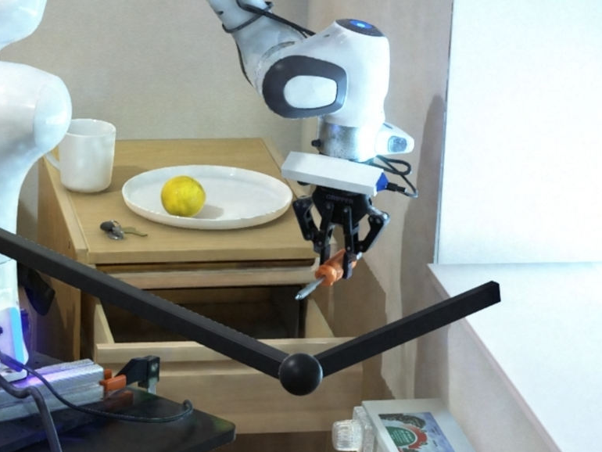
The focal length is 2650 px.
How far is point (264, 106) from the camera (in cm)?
466.0
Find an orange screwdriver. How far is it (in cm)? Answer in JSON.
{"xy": [321, 276], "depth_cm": 359.6}
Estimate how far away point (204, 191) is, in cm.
404.2
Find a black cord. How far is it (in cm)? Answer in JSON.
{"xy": [137, 420], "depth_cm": 323.0}
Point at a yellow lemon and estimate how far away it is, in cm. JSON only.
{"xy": [173, 201], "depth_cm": 401.5}
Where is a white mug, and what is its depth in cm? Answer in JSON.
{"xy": [91, 156], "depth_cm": 412.9}
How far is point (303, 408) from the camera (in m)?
3.802
